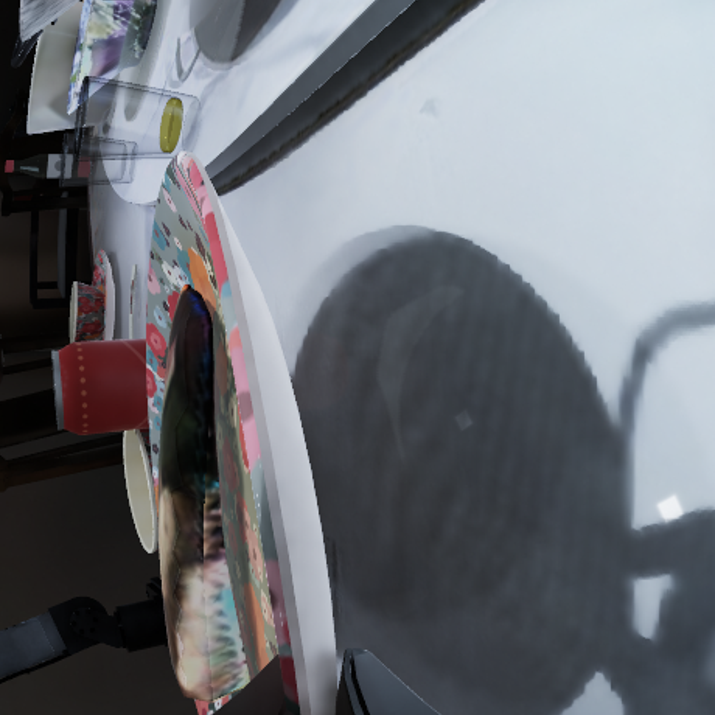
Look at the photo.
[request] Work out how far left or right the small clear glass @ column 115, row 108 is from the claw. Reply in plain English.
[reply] The arm's lateral step to align the jaws with the small clear glass @ column 115, row 108 is 11.3 centimeters to the left.
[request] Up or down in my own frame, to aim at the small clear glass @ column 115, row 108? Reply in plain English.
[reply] The gripper, to aim squarely at the small clear glass @ column 115, row 108, must move in the image up.
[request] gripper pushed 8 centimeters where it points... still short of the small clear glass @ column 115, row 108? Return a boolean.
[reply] true
